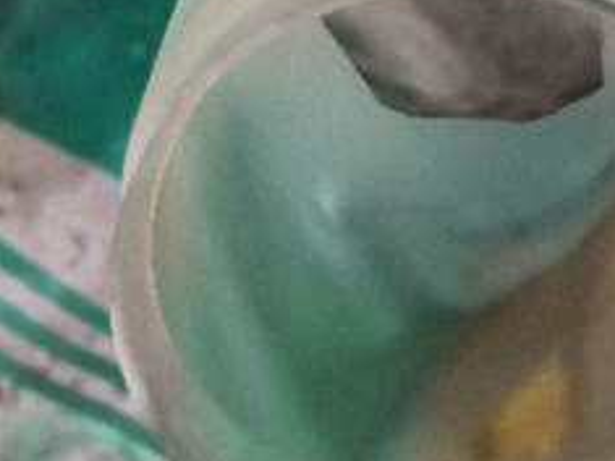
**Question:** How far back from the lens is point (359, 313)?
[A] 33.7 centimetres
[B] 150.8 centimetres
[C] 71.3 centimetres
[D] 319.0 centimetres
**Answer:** [A]

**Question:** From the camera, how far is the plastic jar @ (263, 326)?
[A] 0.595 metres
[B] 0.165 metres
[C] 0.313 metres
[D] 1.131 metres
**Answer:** [C]

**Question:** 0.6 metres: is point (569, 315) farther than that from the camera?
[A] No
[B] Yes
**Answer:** [A]

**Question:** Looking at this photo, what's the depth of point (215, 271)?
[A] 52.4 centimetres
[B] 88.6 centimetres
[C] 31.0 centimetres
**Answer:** [C]

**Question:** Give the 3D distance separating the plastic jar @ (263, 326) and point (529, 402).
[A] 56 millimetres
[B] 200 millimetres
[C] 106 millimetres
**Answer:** [A]

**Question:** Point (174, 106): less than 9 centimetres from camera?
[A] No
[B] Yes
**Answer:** [A]

